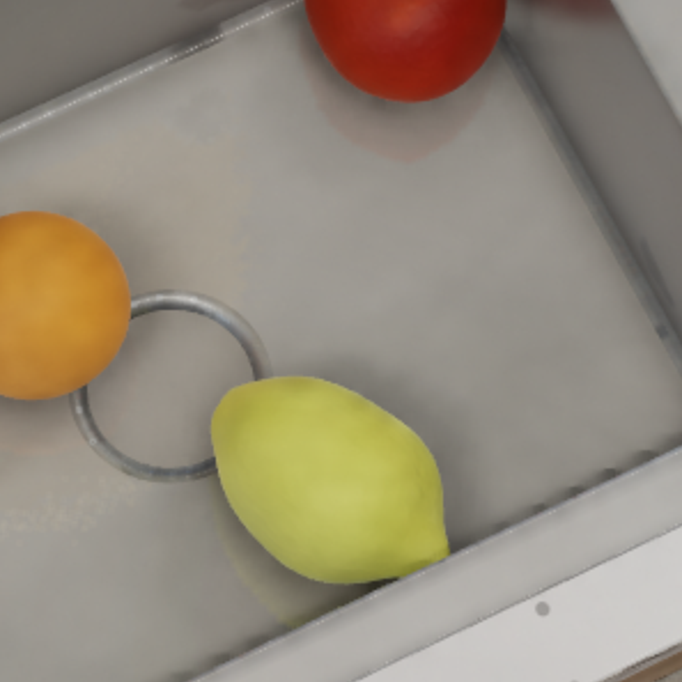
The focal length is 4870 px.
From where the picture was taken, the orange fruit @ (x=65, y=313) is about 1.032 m away.
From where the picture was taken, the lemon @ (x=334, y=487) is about 1.018 m away.
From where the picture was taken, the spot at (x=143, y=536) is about 1.056 m away.
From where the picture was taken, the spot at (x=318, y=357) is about 1.069 m away.
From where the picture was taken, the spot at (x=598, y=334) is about 1.071 m away.
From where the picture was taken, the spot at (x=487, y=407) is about 1.065 m away.
